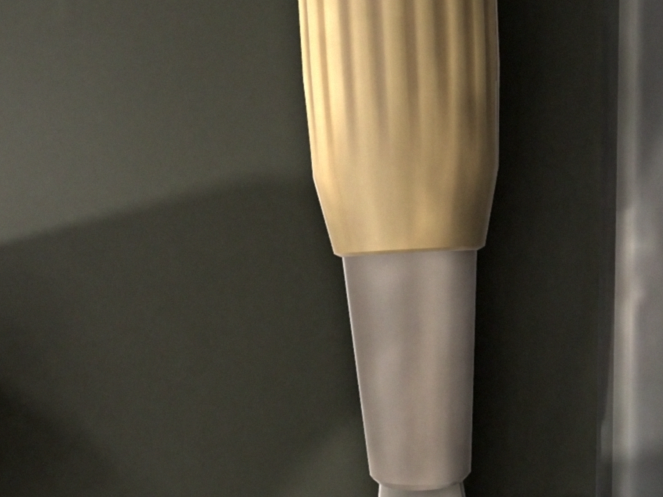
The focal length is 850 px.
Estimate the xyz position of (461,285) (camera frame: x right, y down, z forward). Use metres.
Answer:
(0.017, 0.005, 0.110)

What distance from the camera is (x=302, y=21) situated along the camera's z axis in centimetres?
11.4

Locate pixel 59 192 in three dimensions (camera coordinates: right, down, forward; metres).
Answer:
(-0.041, -0.008, 0.131)

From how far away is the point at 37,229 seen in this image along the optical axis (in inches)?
5.13

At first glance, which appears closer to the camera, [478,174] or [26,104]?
[478,174]

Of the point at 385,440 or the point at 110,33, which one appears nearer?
the point at 385,440

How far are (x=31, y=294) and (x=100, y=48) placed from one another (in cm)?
3.9

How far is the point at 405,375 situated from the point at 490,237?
0.032m

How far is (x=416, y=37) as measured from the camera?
104mm

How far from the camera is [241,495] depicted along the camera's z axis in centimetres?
12.7

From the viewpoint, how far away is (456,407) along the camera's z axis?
0.110 meters

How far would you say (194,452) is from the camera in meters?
0.128

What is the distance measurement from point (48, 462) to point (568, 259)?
0.085 m

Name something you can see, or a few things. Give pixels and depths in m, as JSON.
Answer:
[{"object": "wooden handled steel chisel", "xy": [417, 214], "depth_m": 0.106}]

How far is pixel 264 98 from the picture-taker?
13.2 centimetres

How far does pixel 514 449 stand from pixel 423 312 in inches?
1.34

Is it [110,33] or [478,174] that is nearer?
[478,174]

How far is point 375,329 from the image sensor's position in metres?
0.110
